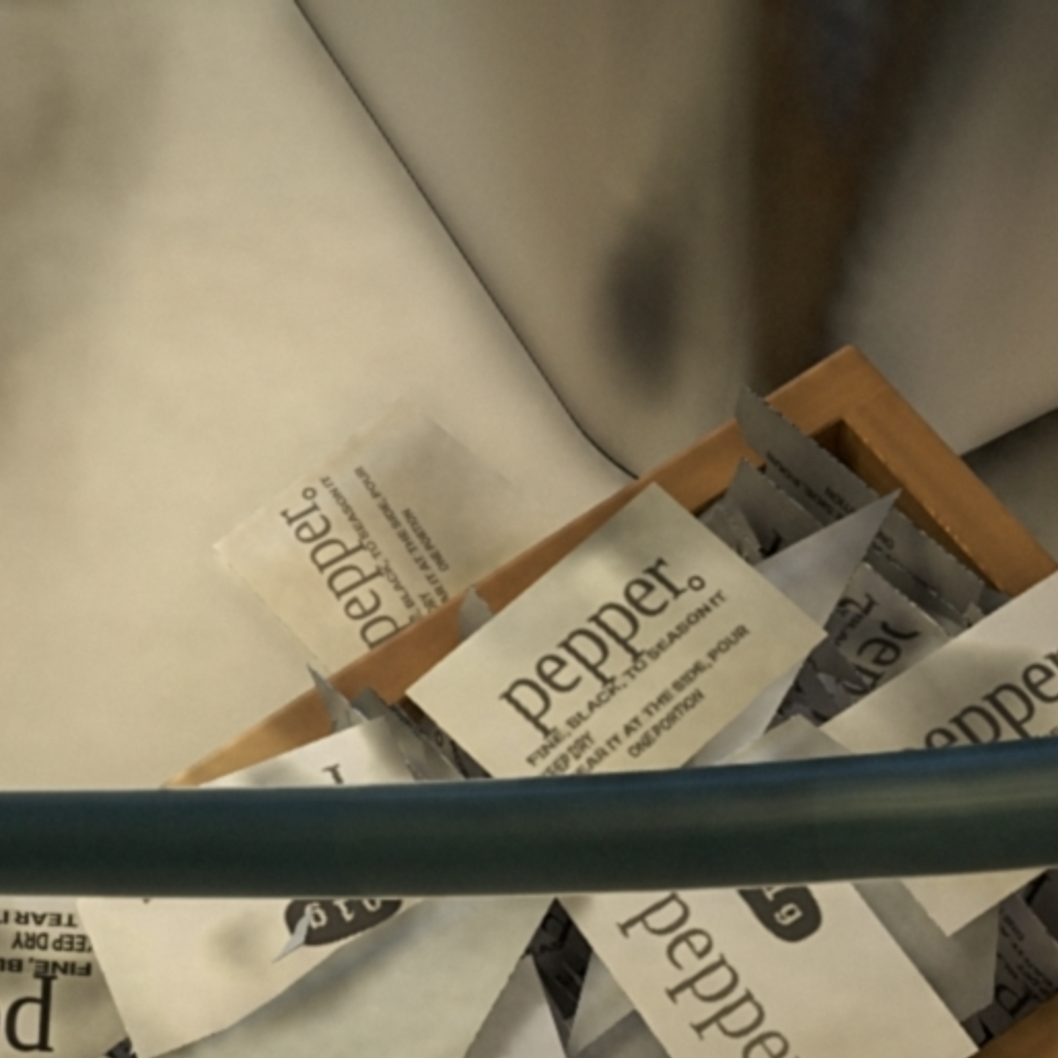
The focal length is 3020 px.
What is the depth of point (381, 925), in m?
0.329
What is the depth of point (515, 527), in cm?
43.7
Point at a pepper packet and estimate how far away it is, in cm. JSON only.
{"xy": [750, 976], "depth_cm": 32.6}
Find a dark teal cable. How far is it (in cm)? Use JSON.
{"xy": [523, 834], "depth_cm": 20.5}
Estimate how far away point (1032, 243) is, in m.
0.395
